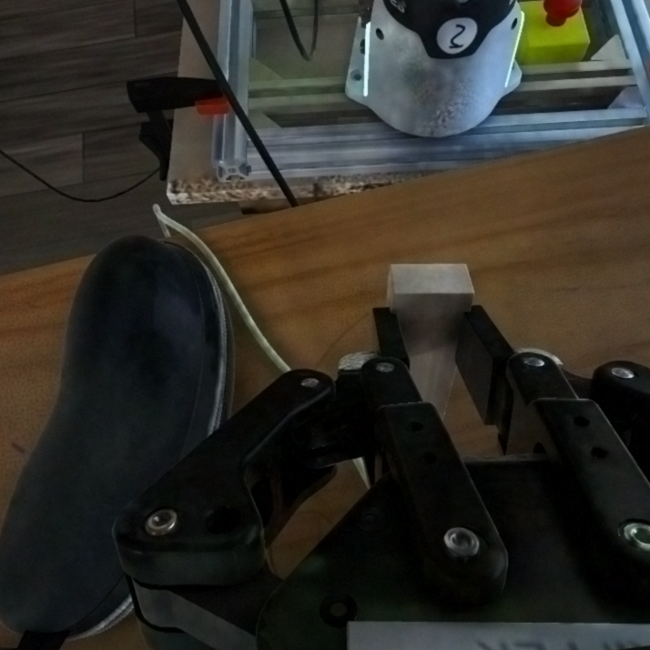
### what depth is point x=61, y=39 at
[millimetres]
1698 millimeters

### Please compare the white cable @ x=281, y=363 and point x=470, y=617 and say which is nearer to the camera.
Point x=470, y=617

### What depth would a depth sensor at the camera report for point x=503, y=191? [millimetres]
285 millimeters

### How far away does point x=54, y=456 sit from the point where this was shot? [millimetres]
174 millimeters

